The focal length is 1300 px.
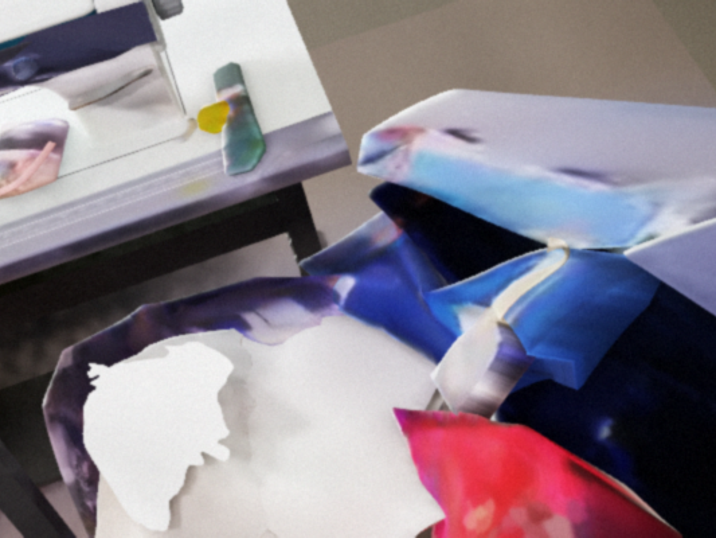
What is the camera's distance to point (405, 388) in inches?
68.19

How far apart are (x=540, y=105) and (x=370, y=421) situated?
467mm

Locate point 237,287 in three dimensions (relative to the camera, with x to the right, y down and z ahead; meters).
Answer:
(-0.164, 0.025, 1.762)

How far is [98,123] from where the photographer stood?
171.4 centimetres

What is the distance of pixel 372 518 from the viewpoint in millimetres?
1567

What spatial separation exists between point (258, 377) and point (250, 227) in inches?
18.55

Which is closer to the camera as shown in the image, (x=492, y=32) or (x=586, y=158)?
(x=586, y=158)

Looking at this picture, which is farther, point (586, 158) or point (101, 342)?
point (101, 342)

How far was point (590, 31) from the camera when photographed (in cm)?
277.1

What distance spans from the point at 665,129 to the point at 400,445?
529 millimetres

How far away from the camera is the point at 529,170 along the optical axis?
1.671 meters

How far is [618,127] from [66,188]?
722 mm

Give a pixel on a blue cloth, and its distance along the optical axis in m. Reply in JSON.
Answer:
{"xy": [388, 269], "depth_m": 1.728}

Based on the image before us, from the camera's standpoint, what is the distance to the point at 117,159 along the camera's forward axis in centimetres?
172.3

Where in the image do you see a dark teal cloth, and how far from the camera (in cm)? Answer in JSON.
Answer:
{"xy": [246, 137], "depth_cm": 169.4}

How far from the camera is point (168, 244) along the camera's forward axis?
2.087 metres

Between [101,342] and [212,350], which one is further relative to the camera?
[101,342]

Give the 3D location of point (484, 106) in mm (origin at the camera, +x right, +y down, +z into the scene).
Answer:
(165, -212, 1701)

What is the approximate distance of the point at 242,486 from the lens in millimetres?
1562
